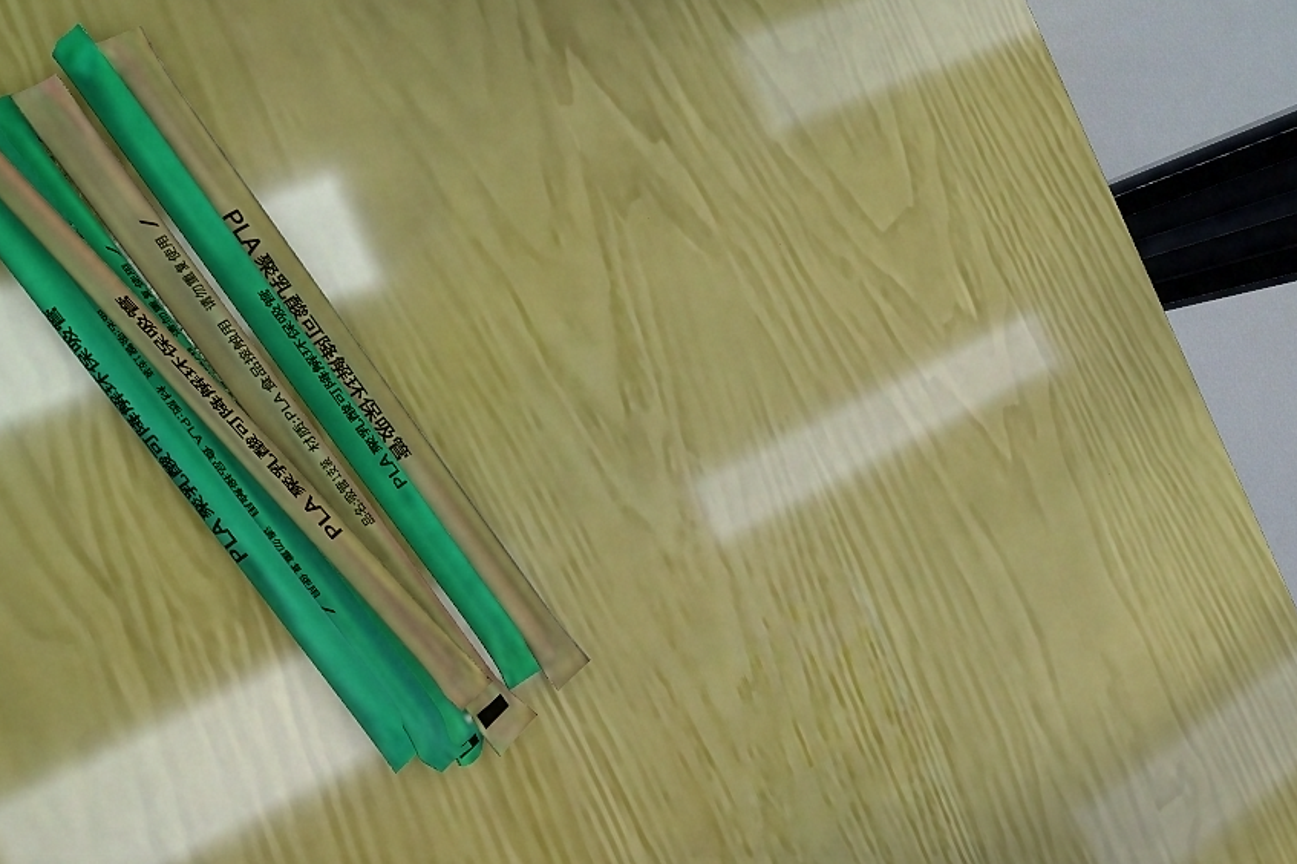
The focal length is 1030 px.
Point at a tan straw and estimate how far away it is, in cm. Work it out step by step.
Location: (548, 636)
Endpoints: (118, 35), (575, 675)
Size in the image = √((575 - 118)² + (675 - 35)²) = 786 px
True size ≈ 24.0 cm
Distance from the camera = focal length × true size / size in the image = 1030 × 24.0 / 786 = 31.5 cm
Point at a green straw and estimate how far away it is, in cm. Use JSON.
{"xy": [152, 426], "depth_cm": 29.6}
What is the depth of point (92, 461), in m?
0.29
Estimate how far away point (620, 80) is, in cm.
36.1
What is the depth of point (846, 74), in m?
0.39
